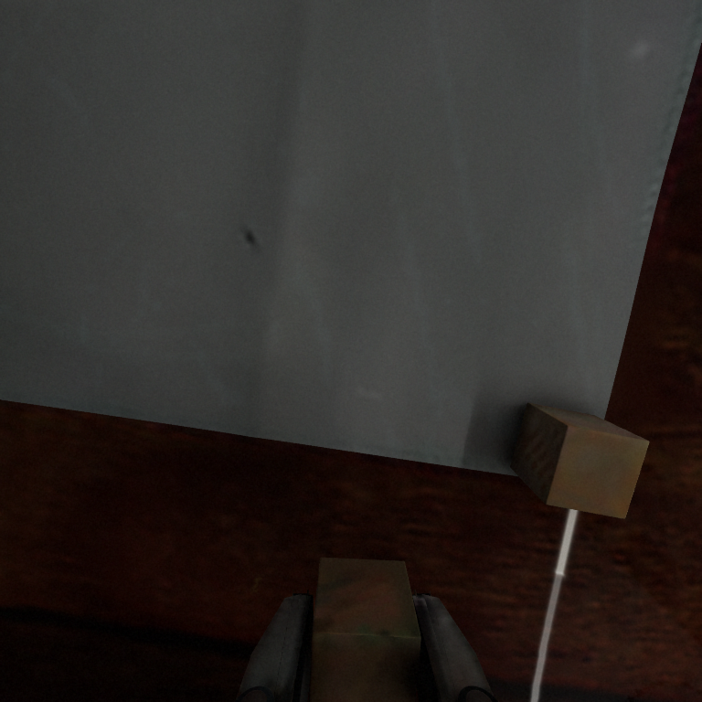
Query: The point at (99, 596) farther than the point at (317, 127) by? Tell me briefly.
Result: 2.7 centimetres behind.
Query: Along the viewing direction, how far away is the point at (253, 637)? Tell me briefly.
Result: 17.2 centimetres, roughly.
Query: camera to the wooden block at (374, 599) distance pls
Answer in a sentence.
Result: I'd estimate 11.2 centimetres.
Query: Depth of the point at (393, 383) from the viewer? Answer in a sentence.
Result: The depth is 15.6 centimetres.
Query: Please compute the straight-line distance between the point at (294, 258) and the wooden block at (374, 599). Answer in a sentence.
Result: The distance is about 12.2 centimetres.
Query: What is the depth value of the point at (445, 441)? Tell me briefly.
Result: Approximately 15.9 centimetres.
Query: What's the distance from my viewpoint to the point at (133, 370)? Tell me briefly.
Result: Around 15.5 centimetres.
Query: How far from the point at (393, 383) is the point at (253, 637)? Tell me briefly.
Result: Best guess: 13.7 centimetres.
